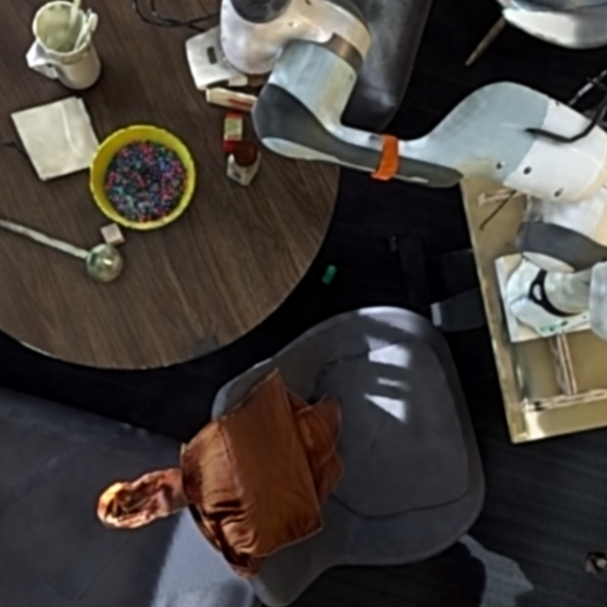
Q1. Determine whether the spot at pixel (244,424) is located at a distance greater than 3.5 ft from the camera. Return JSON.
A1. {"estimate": true}

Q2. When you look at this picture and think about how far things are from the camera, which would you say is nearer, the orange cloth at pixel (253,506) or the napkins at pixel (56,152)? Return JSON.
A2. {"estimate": "napkins"}

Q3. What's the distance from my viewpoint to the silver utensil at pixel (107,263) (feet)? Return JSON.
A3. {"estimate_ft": 3.7}

